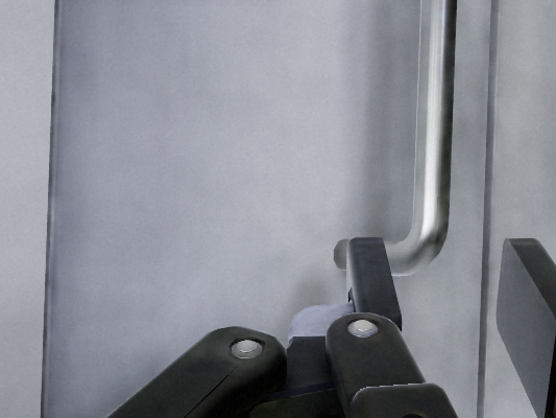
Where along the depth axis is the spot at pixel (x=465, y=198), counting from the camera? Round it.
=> The spot at pixel (x=465, y=198) has a depth from the camera of 23 centimetres.
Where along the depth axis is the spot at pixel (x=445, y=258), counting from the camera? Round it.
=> The spot at pixel (x=445, y=258) has a depth from the camera of 23 centimetres.
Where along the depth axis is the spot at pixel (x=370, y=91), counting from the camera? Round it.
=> The spot at pixel (x=370, y=91) has a depth from the camera of 20 centimetres.
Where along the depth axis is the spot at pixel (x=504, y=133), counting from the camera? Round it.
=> The spot at pixel (x=504, y=133) has a depth from the camera of 24 centimetres.
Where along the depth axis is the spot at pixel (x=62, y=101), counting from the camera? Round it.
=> The spot at pixel (x=62, y=101) has a depth from the camera of 14 centimetres.
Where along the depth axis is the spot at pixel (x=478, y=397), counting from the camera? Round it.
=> The spot at pixel (x=478, y=397) has a depth from the camera of 24 centimetres.
